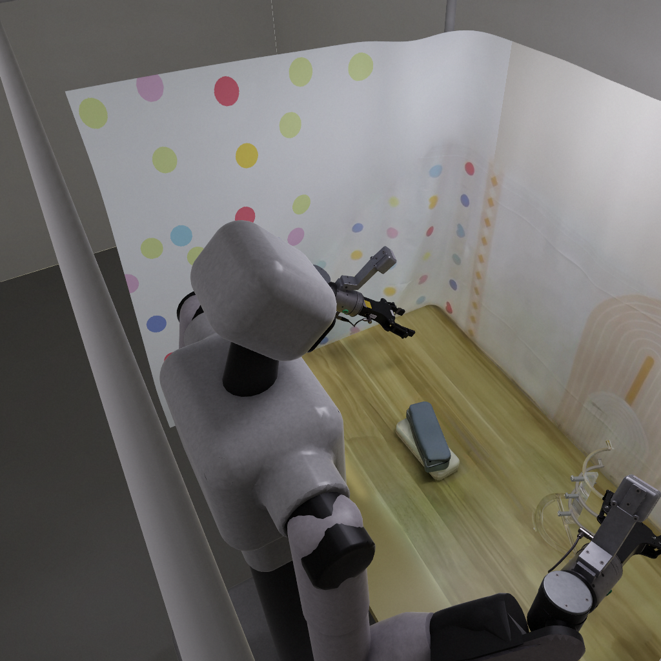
### How much distance separates the camera from the cream glasses case at <408, 438>? Measure in cm.
132

### How much distance separates the camera from the grey glasses case at <425, 415>? Measure in cm.
131

### How much distance separates the camera from the clear display rack at <579, 501>? Measure in cm.
112

### How much distance separates the camera from pixel <150, 250>? Measure in cm.
120

### How much distance separates the camera from pixel <462, 342>? Measure in cm.
158

### How much distance separates the camera from pixel <432, 328>? Measure in cm.
162

### Compute the depth of pixel <251, 477> in camera coordinates. Measure in cm.
71

### What depth does the camera see pixel <381, 378> at? Measure in cm.
149

